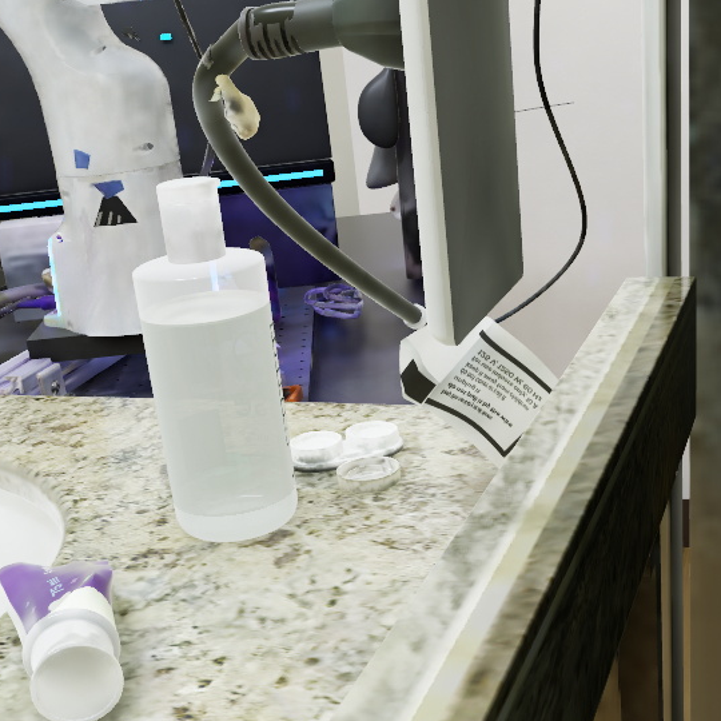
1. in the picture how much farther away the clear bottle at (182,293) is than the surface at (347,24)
8.4 inches.
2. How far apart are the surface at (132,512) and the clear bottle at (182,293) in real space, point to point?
5.5 inches.
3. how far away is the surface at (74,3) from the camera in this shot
42.8 inches.
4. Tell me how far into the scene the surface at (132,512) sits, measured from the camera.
24.1 inches.
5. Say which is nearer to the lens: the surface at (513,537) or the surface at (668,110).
The surface at (513,537).
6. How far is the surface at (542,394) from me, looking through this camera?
23.7 inches.
